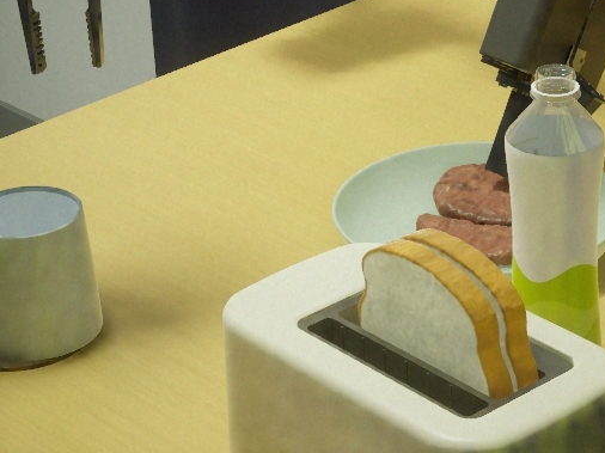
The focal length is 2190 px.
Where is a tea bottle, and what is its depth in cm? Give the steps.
Position in the image: (545, 182)
Opposite edges: (510, 203), (598, 205)
Size in the image = sqrt((598 - 510)^2 + (205 - 203)^2) = 88 px
Actual size: about 5.7 cm
Distance from the camera = focal length * actual size / size in the image = 2190 * 5.7 / 88 = 141.9 cm
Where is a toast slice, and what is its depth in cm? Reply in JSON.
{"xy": [403, 298], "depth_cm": 116.5}
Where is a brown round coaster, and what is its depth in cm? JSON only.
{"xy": [13, 367], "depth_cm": 149.3}
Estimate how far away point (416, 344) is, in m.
1.170
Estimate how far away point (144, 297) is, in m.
1.582
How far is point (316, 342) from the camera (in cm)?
118.1
